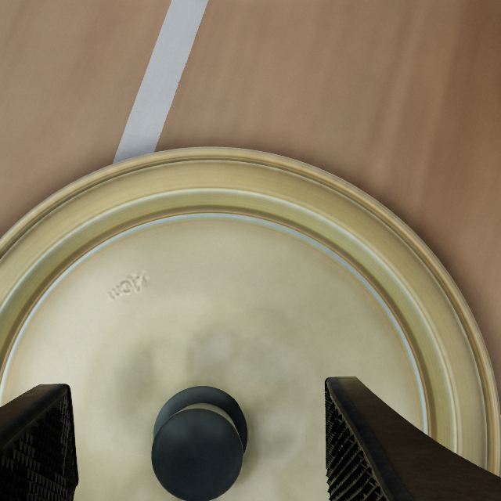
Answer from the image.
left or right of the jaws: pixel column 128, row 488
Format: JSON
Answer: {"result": "left"}
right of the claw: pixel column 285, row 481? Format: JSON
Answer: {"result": true}
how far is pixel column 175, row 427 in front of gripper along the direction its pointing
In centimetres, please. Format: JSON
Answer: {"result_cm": 2.7}
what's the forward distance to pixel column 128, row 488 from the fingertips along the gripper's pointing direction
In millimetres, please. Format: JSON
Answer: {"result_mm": 42}
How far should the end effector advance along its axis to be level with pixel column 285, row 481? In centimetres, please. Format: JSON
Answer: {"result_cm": 4.1}
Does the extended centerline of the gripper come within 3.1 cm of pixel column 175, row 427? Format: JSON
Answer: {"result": true}
